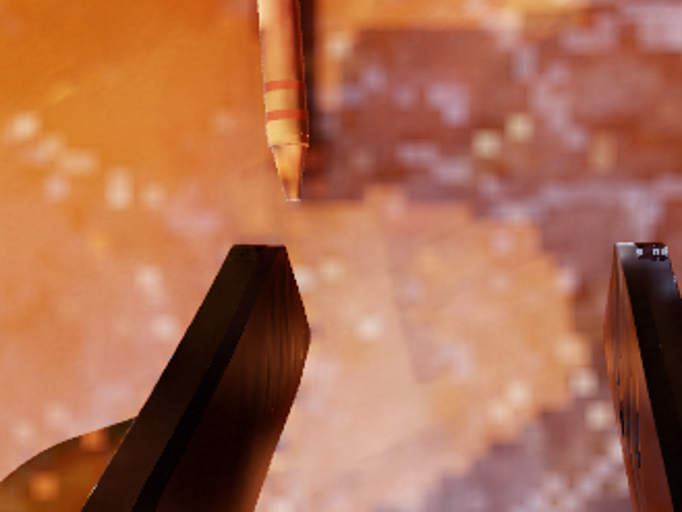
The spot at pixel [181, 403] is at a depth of 0.071 meters.
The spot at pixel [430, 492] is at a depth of 0.126 meters.
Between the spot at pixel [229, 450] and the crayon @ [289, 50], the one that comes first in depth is the spot at pixel [229, 450].
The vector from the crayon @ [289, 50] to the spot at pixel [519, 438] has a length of 0.090 meters.
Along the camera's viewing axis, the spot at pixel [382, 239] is 0.125 meters out.
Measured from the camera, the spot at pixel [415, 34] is 0.120 meters away.
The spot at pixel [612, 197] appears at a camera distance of 0.111 meters.
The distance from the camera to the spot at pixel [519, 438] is 0.120 meters.
